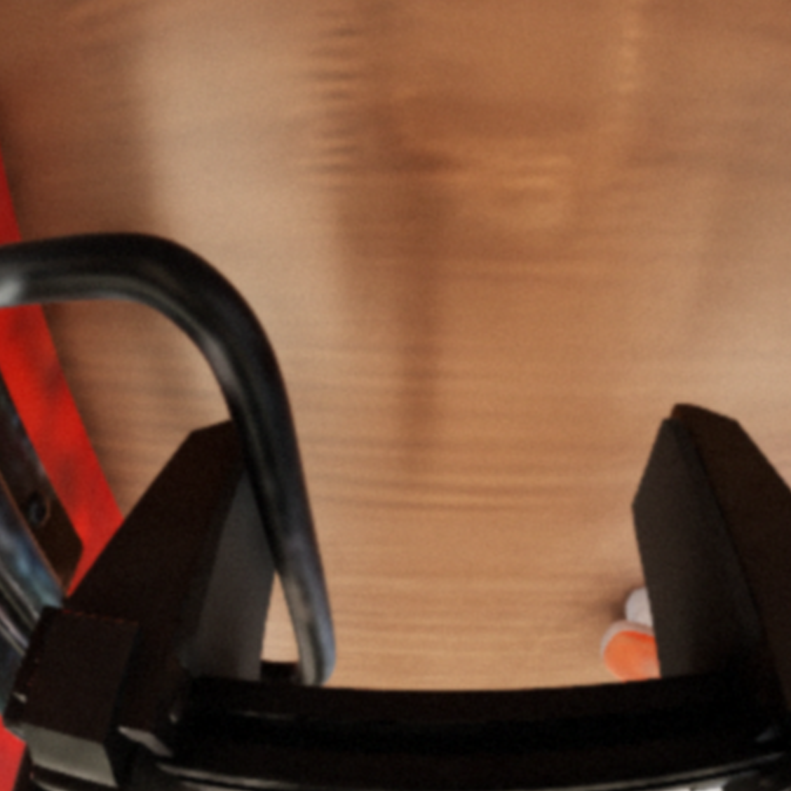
Distance of the point at x=348, y=637 from the lens?
[1] 95 millimetres
[2] 50 millimetres
[3] 26 millimetres
[4] 180 millimetres

4

How far is the point at x=418, y=73 from where the fingertips are?
[1] 22 millimetres
[2] 35 millimetres
[3] 90 millimetres
[4] 56 millimetres

4

How far is the point at x=348, y=637 laterally from where the fingertips are?
[1] 33 millimetres to the left
[2] 33 millimetres to the right

1

